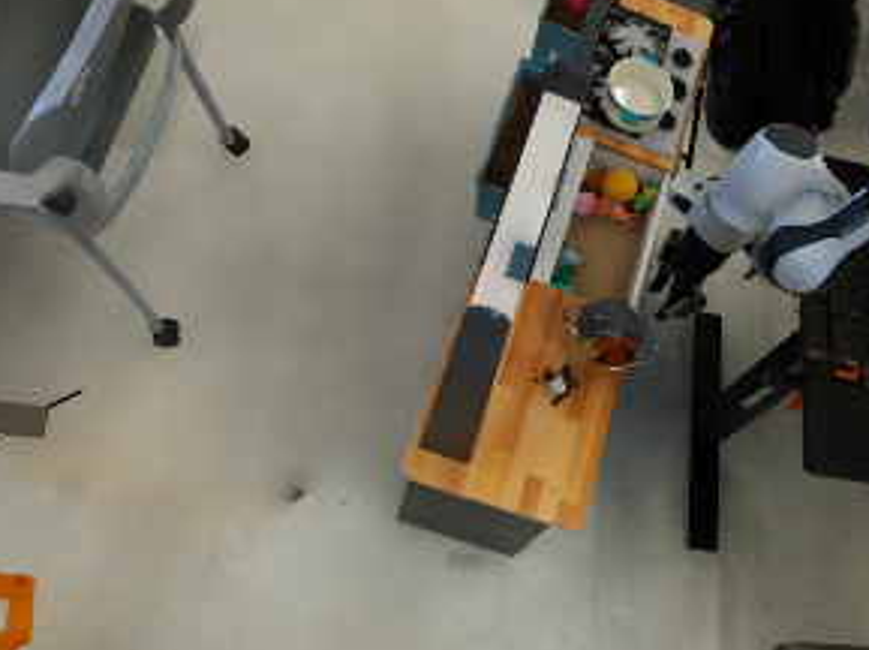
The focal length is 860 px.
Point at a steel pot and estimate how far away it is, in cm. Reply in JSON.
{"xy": [611, 320], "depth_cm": 150.3}
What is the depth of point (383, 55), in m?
2.25
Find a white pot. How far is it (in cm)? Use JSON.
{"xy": [629, 82], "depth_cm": 163.1}
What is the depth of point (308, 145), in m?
2.12
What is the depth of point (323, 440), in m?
1.90
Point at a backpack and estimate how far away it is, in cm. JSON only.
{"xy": [771, 55], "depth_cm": 235.8}
